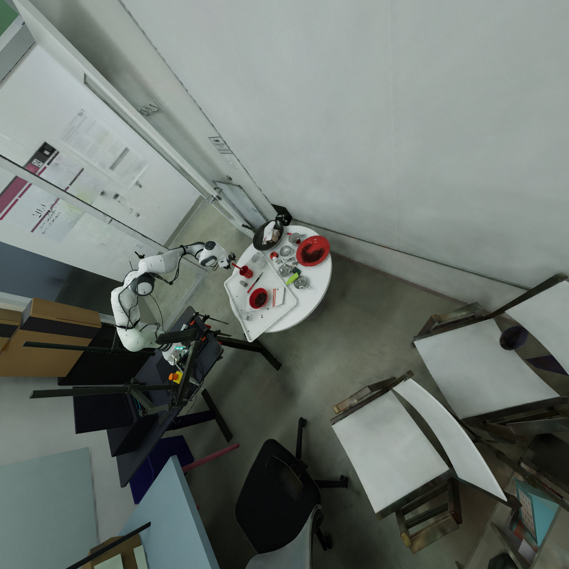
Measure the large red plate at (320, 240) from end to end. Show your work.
Actual size ≈ 25.7 cm
Edges: (300, 263), (325, 238)
Size in pixels = √((325 − 300)² + (263 − 238)²) = 35 px
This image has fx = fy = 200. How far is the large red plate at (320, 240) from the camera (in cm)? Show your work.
Depth = focal length × actual size ÷ size in pixels = 200 × 25.7 ÷ 35 = 146.9 cm
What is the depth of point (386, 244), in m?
1.35
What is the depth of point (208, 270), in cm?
321.2
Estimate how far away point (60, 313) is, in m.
1.94
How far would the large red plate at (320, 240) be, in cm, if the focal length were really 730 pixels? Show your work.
Depth = focal length × actual size ÷ size in pixels = 730 × 25.7 ÷ 35 = 536.0 cm
